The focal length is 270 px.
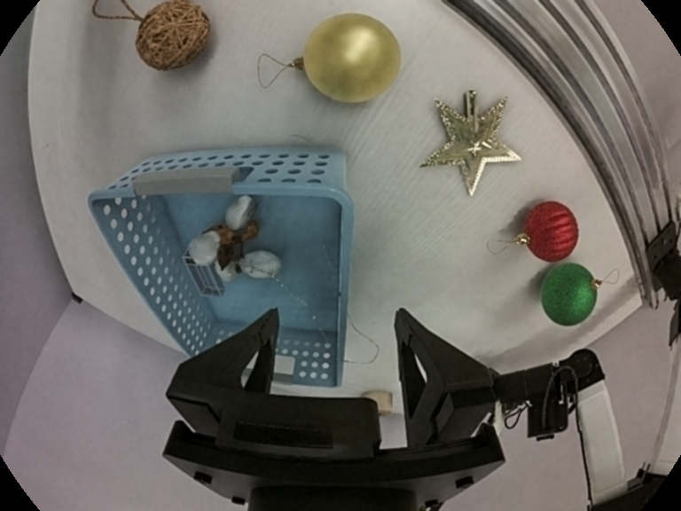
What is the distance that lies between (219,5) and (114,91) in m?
0.132

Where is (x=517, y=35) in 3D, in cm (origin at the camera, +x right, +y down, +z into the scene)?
(12.1, -15.0, 11.3)

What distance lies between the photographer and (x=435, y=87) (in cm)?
16.3

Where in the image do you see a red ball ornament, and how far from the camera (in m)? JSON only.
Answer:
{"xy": [559, 223], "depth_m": 0.180}

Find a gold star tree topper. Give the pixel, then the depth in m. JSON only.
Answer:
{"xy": [466, 135], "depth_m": 0.179}

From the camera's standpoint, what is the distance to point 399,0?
0.398ft

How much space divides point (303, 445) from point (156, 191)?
160 mm

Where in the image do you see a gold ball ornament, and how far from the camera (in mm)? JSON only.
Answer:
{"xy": [354, 51], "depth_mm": 109}

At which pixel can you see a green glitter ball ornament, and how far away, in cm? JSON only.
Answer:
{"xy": [563, 303], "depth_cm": 22.8}

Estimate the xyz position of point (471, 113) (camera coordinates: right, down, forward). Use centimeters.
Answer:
(9.6, -10.5, 16.5)

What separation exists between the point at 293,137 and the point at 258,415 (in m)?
0.193

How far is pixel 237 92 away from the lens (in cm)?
17.3

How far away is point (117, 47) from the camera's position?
130 millimetres

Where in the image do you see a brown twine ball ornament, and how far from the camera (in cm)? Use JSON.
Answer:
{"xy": [178, 40], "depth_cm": 10.9}

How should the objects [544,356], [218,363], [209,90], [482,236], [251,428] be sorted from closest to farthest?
[251,428]
[218,363]
[209,90]
[482,236]
[544,356]

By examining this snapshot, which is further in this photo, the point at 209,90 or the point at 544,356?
the point at 544,356

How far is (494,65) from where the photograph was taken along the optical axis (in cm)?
14.3

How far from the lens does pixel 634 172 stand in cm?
15.4

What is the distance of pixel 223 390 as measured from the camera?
0.073 metres

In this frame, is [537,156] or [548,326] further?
[548,326]

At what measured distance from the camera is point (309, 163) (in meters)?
0.173

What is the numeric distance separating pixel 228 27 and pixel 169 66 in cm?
5.2
